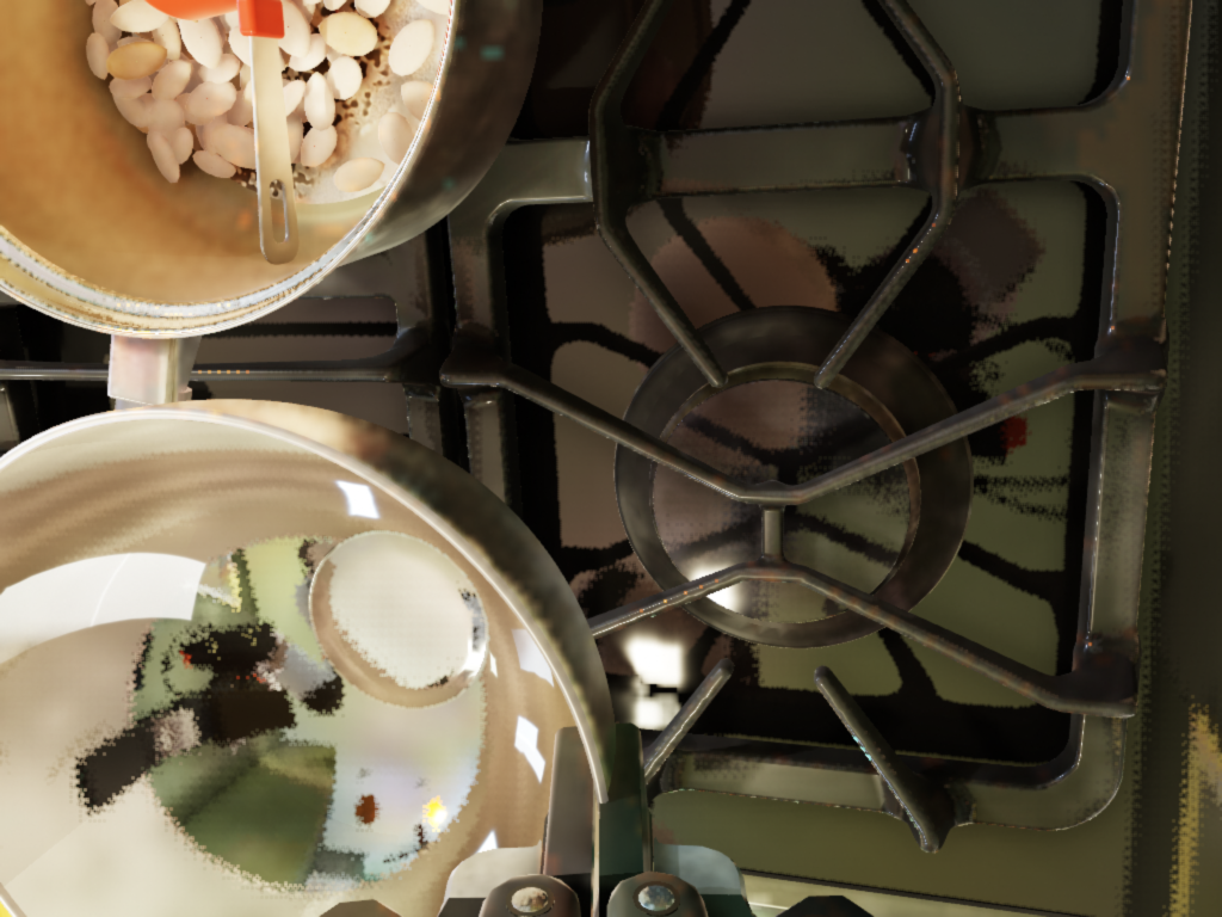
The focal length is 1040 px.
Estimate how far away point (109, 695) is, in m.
0.207
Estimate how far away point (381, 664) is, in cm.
22.0
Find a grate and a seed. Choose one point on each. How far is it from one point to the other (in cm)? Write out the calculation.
Grate: pixel (1102, 691), depth ≈ 31.8 cm
Seed: pixel (346, 174), depth ≈ 32.3 cm
Difference across the image ≈ 28.1 cm
Depth difference = 32.3 − 31.8 = 0.5 cm
Total distance = √(difference across the image² + depth difference²) = √(28.1² + 0.5²) = 28.1 cm
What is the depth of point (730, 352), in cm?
36.5
